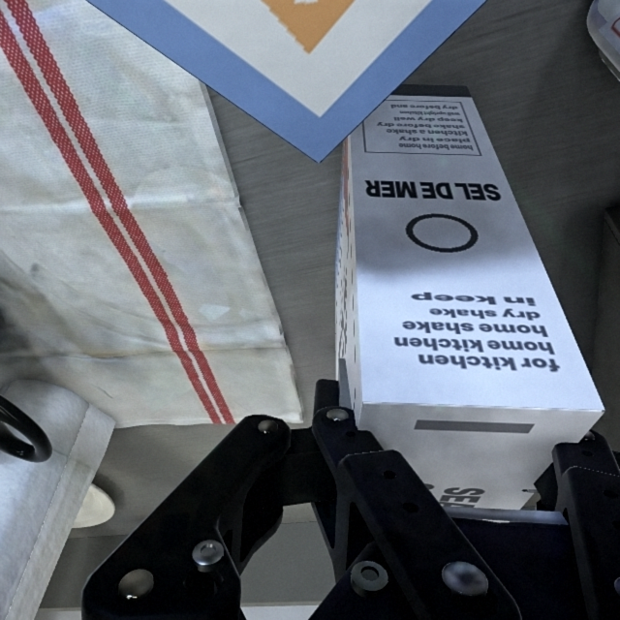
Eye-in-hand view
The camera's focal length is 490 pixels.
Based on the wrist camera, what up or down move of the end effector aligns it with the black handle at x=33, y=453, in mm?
Just 113 millimetres down.
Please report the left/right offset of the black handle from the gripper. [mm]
It comes to 225 millimetres left.
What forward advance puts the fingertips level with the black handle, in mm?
120 millimetres forward.
